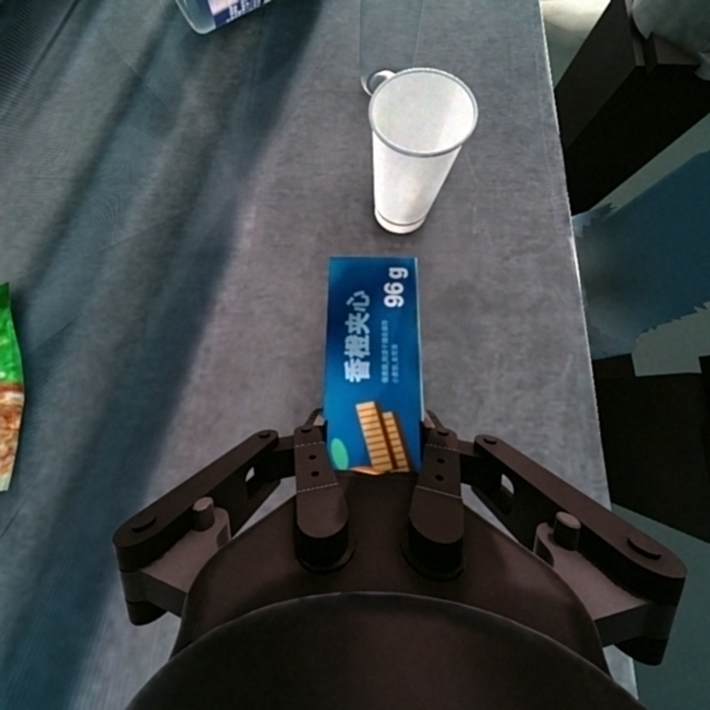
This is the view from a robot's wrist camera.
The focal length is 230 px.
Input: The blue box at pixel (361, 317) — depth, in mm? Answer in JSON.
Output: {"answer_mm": 134}
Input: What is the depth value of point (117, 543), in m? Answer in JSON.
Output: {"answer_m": 0.056}
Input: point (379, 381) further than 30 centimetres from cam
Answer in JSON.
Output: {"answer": false}
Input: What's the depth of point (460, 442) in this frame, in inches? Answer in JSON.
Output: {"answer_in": 4.3}
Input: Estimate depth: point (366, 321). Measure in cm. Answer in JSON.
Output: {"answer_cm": 13.3}
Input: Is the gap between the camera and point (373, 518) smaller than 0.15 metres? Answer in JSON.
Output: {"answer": true}
